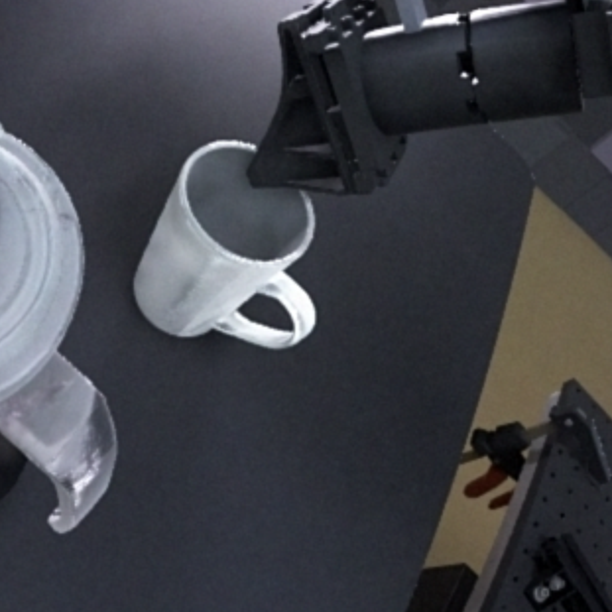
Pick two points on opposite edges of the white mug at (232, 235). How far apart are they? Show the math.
True size ≈ 12.5 cm
Edge pixels: (220, 330), (244, 143)
Size in the image = √((244 − 220)² + (330 − 143)²) = 189 px
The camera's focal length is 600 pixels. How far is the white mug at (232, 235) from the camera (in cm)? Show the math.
Distance from the camera = focal length × true size ÷ size in the image = 600 × 12.5 ÷ 189 = 39.7 cm
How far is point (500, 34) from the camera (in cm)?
25.6
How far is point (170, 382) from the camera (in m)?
0.389
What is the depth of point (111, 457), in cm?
16.8
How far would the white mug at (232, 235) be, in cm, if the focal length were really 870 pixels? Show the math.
Distance from the camera = focal length × true size ÷ size in the image = 870 × 12.5 ÷ 189 = 57.5 cm
